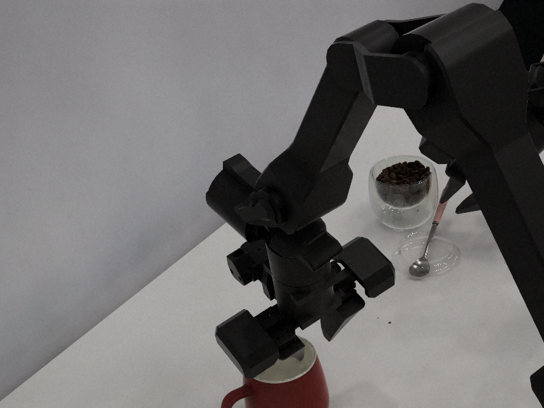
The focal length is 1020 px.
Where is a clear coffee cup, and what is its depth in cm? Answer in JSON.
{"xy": [398, 198], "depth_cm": 136.3}
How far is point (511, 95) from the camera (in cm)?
66.2
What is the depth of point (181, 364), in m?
1.241
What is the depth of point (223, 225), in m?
1.487
